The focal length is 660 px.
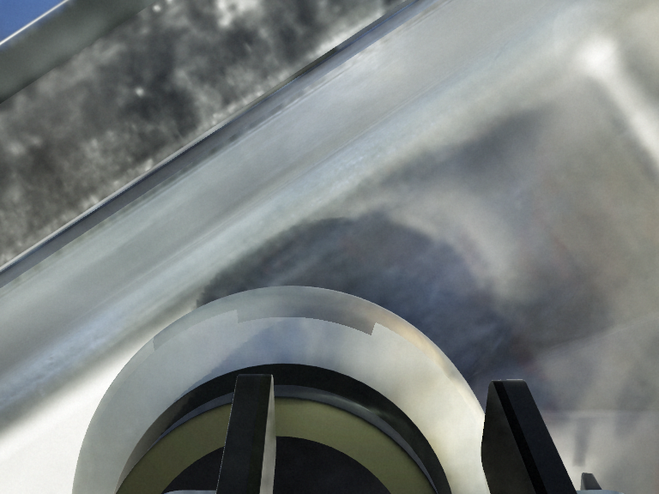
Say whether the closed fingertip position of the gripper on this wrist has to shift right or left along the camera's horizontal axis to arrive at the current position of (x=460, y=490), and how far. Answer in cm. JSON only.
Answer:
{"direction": "right", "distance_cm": 3.4}

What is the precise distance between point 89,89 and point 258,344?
99 millimetres

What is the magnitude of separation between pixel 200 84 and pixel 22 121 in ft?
0.183

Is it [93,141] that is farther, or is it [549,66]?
[549,66]

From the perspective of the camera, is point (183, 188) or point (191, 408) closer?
point (191, 408)

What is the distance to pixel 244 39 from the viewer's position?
20.5 centimetres

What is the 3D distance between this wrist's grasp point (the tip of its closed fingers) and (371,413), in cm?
6.7

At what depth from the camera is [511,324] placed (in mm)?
344

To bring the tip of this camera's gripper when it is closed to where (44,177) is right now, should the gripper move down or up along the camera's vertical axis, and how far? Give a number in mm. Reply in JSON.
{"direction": "up", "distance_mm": 53}

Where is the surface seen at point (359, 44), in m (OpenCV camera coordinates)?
(0.009, -0.064, 0.209)

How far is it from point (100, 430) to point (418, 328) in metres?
0.170

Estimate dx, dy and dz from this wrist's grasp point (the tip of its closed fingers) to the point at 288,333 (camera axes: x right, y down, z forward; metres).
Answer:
(-0.024, -0.002, 0.098)

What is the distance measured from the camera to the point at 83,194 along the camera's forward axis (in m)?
0.202

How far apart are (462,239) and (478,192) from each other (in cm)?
2.6

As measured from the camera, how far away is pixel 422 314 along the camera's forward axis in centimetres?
34.6

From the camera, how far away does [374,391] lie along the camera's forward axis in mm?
214

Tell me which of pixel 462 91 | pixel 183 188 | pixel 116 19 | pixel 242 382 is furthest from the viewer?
pixel 462 91

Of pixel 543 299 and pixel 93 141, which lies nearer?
pixel 93 141

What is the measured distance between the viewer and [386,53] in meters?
0.234

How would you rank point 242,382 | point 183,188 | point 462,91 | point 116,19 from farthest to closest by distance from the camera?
1. point 462,91
2. point 183,188
3. point 116,19
4. point 242,382

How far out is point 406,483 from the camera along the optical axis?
18.1cm

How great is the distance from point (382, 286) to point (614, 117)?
5.94 inches

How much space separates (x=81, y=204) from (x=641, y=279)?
0.277 metres

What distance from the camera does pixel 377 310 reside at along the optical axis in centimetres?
25.3

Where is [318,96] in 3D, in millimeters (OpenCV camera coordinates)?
(-4, -53, 232)

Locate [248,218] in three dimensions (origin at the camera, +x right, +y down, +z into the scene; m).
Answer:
(-0.039, -0.014, 0.322)

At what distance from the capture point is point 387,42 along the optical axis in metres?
0.225
